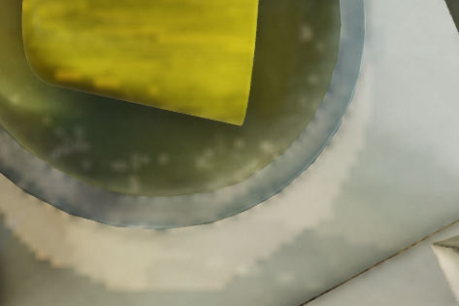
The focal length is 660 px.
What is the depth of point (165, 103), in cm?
25.6
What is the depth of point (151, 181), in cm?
26.7
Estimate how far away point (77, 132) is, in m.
0.28
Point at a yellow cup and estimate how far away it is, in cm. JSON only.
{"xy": [140, 1], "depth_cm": 23.5}
